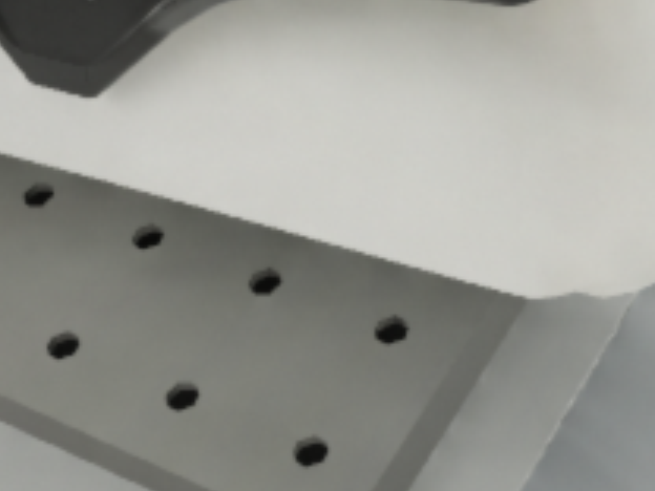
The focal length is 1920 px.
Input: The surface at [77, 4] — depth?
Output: 0.254 metres
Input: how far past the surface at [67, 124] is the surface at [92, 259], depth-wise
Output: 0.044 metres
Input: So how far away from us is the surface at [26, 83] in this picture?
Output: 0.291 metres
